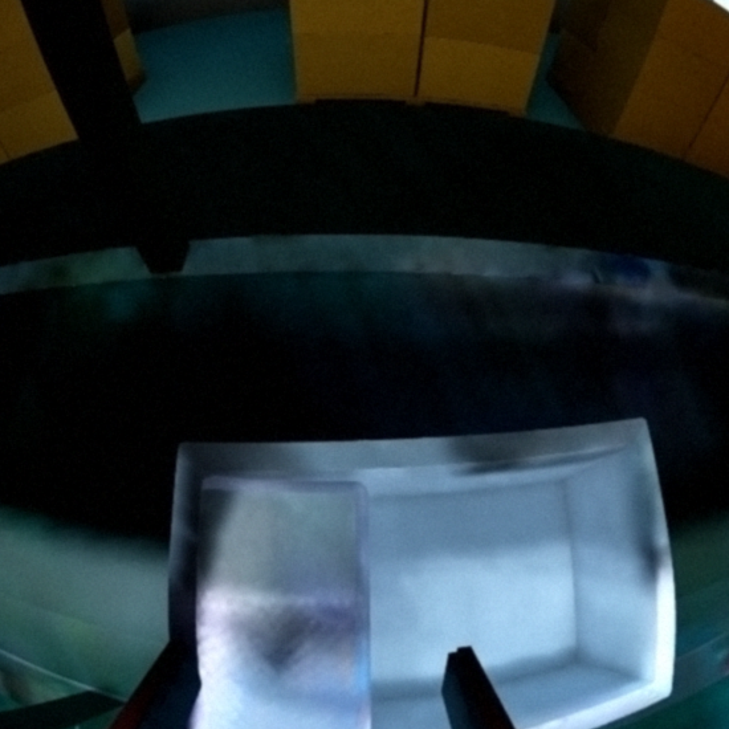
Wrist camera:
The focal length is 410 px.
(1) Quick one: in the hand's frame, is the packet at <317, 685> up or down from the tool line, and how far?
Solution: Down 0.05 m.
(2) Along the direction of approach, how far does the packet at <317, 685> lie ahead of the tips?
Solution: 0.03 m.
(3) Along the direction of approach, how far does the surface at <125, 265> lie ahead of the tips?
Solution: 0.29 m.
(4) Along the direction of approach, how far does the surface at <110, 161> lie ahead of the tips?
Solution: 0.16 m.
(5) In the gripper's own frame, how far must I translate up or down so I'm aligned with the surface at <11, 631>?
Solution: Down 0.15 m.
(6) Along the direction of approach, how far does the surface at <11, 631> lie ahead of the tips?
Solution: 0.10 m.
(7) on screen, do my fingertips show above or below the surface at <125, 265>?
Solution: Below.
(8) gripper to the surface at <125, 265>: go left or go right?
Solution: Left.
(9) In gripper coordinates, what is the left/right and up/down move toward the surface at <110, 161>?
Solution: Left 0.17 m and up 0.24 m.
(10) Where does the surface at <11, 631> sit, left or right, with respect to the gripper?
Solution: Left.
